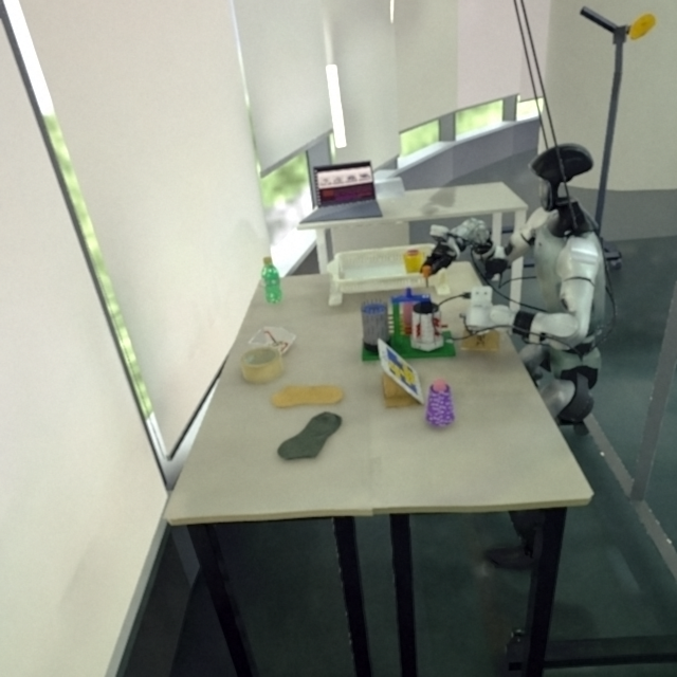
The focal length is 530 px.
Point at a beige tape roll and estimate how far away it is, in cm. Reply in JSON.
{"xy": [253, 370], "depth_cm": 138.6}
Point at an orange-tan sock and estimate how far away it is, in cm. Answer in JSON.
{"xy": [300, 398], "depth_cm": 131.2}
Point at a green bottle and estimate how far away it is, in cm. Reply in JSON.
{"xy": [274, 284], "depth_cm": 179.7}
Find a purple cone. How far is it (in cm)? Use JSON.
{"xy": [444, 415], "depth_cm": 114.4}
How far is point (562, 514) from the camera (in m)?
1.005
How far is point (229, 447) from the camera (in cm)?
117.7
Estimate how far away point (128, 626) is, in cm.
118.7
